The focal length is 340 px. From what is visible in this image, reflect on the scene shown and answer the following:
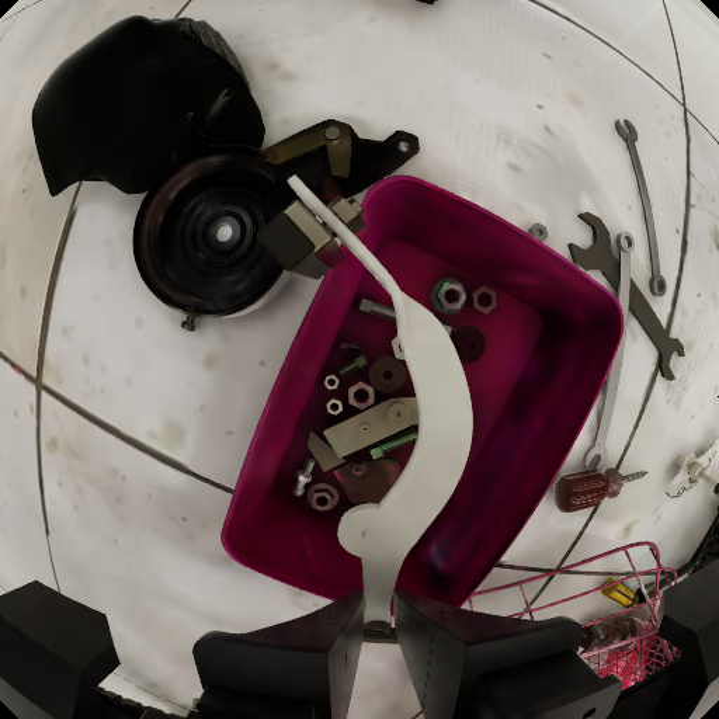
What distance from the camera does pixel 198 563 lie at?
8.99 inches

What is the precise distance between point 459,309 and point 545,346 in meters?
0.060

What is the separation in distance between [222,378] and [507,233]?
0.600 feet

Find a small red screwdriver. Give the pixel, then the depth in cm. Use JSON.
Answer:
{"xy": [582, 495], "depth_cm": 18.8}

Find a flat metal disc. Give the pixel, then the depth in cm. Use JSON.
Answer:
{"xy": [400, 375], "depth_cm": 20.1}

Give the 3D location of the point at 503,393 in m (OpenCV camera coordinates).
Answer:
(0.092, 0.022, 0.204)

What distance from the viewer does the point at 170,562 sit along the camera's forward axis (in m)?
0.229

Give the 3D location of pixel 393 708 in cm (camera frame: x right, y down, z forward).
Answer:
(4.3, 43.1, 26.2)

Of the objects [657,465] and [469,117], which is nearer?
[469,117]

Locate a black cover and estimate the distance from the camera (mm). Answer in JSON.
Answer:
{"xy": [125, 75], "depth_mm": 99}

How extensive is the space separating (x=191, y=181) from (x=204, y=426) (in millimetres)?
164

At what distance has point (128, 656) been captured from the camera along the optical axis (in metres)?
0.261

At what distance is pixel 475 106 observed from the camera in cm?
18.1

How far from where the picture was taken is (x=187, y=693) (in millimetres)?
269

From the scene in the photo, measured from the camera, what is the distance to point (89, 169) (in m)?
0.135

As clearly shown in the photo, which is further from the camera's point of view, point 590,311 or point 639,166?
point 639,166

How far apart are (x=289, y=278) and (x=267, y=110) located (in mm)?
123

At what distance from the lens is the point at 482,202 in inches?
7.53

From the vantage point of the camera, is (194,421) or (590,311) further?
(194,421)

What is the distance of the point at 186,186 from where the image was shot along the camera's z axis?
7.28 inches
